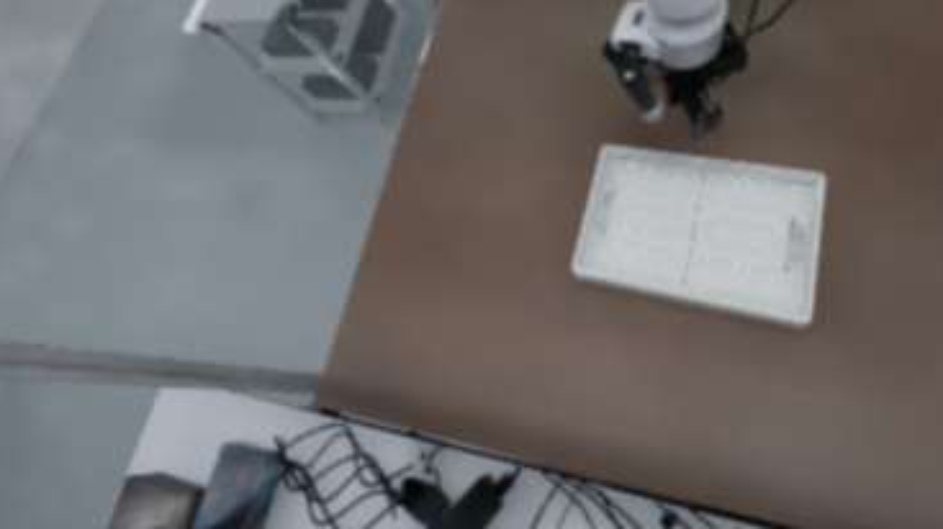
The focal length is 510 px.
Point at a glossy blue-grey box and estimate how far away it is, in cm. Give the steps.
Pixel: (232, 507)
Edge pixels: (208, 483), (271, 504)
Span in pixels = √((271 − 208)² + (504 − 483)²) = 66 px
Real span ≈ 13.1 cm
Depth = focal length × real span ÷ span in pixels = 510 × 13.1 ÷ 66 = 101.2 cm
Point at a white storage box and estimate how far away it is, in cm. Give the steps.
Pixel: (695, 234)
Edge pixels: (586, 213), (819, 252)
Span in pixels = √((819 − 586)² + (252 − 213)²) = 236 px
Real span ≈ 42.3 cm
Depth = focal length × real span ÷ span in pixels = 510 × 42.3 ÷ 236 = 91.4 cm
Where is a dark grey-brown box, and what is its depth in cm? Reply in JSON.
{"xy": [155, 517], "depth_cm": 98.5}
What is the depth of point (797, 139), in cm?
102.6
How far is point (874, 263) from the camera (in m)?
0.909
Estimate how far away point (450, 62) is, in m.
1.333
